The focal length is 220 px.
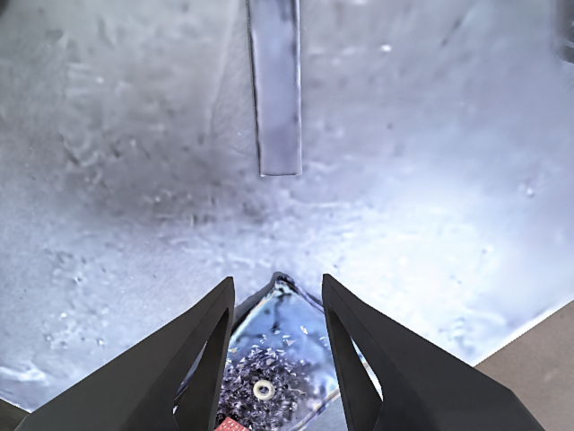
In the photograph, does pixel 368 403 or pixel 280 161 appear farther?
pixel 280 161

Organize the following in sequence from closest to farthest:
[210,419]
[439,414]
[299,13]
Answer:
[439,414]
[210,419]
[299,13]

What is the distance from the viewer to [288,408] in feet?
0.612

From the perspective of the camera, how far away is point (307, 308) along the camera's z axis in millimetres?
164

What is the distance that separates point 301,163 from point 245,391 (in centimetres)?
19.1

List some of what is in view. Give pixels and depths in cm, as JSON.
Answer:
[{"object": "small off-white ring", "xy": [262, 397], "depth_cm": 17.4}, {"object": "grey ruler", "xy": [283, 19], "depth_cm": 11.6}]

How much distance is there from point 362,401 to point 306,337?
0.095 m

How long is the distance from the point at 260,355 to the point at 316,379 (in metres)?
0.050

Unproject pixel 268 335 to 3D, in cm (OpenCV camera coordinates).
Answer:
(-1.4, 9.4, 17.1)

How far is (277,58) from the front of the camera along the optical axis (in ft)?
0.397

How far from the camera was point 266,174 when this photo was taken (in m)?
0.139

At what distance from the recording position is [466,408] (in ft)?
0.125

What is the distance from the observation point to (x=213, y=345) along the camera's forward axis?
91 millimetres

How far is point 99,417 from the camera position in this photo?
0.123ft

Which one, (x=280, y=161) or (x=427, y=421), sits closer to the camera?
(x=427, y=421)

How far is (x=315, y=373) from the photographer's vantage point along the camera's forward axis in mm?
177

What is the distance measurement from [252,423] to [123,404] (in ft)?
0.702

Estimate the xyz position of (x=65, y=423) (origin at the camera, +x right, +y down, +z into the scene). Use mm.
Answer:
(-37, 35, 37)
